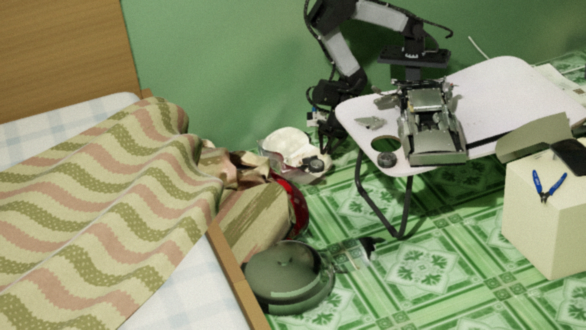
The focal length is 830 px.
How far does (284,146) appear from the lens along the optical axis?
259.3 cm

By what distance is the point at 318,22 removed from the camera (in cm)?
225.6

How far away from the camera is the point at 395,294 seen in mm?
2086

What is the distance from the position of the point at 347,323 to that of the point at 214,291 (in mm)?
506

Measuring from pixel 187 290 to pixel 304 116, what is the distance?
1.125m

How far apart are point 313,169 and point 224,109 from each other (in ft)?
1.105

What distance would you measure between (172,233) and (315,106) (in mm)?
936

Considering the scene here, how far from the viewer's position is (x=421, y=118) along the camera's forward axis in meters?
2.179

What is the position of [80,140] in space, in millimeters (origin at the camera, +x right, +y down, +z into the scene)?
(-534, -60, 2074)

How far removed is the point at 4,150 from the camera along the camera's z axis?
2.102m

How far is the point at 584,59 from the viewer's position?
9.537 ft

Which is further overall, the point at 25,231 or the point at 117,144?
the point at 117,144

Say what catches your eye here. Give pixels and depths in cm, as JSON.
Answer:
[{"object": "black phone", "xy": [574, 153], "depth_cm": 208.9}, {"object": "blue handled flush cutters", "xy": [539, 186], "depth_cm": 200.1}, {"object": "round container", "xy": [287, 263], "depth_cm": 209.7}, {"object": "cream cardboard box", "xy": [559, 224], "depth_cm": 196.2}]

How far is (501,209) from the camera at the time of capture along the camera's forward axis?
2307 mm

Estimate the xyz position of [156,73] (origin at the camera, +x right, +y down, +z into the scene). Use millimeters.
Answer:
(-395, -263, 2381)

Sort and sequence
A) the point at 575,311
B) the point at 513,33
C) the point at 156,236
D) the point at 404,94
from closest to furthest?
1. the point at 156,236
2. the point at 575,311
3. the point at 404,94
4. the point at 513,33

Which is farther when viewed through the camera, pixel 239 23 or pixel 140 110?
pixel 239 23

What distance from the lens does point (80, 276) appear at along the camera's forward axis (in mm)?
1655
